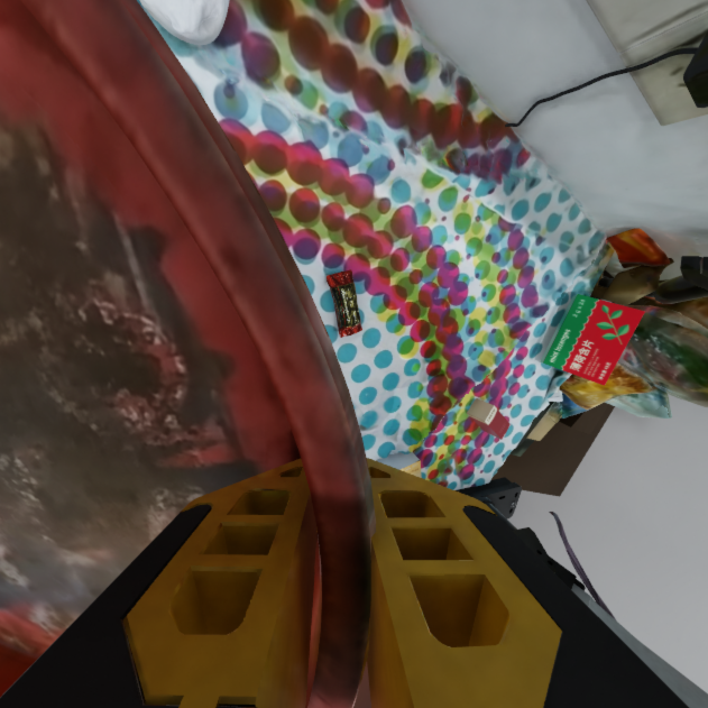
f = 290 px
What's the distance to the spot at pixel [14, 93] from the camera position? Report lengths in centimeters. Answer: Somewhere near 6.0 centimeters.
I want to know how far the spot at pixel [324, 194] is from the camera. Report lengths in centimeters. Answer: About 26.5 centimeters from the camera.
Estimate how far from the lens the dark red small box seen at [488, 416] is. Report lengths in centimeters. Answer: I'd estimate 43.8 centimeters.
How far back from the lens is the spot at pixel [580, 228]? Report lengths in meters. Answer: Depth: 0.427 meters.
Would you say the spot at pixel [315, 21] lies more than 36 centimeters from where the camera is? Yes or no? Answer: No.
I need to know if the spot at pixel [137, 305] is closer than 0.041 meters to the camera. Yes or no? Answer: No.
